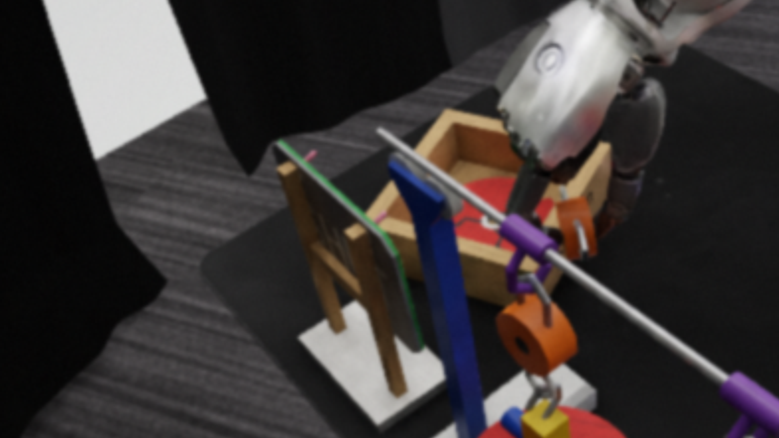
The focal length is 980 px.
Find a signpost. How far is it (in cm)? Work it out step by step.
Pixel: (367, 329)
Endpoints: (291, 215), (406, 414)
Size in the image = √((406 − 291)² + (414 − 215)²) = 230 px
Actual size ≈ 19.1 cm
Depth = focal length × actual size / size in the image = 980 × 19.1 / 230 = 81.4 cm
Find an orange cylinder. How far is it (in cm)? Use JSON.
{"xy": [573, 228], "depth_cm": 71.3}
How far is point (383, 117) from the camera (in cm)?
232.3
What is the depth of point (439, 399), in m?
0.838
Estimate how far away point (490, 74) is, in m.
2.371
